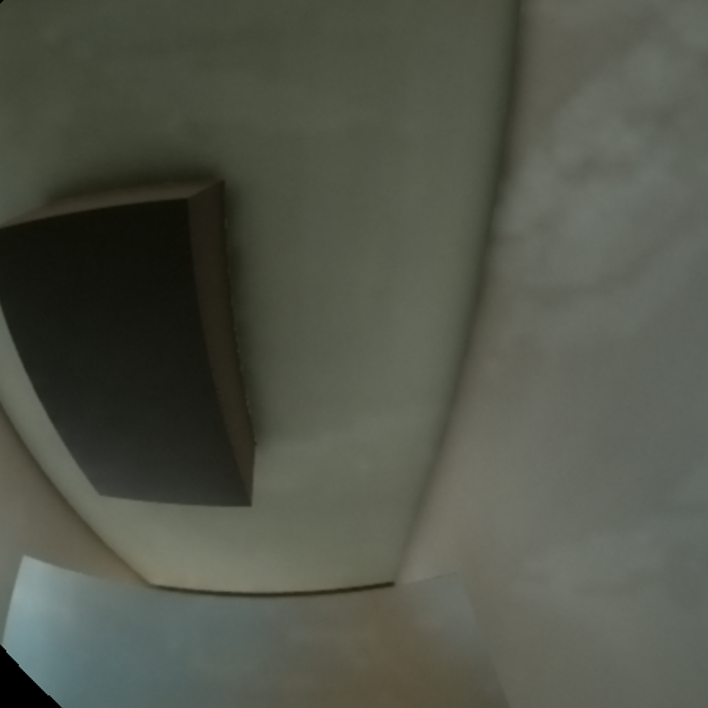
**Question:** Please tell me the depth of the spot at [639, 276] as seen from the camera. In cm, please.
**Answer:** Approx. 5.5 centimetres

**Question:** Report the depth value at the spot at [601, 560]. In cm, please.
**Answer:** Approx. 6.4 centimetres

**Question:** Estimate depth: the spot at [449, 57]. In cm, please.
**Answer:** Approx. 8.0 centimetres

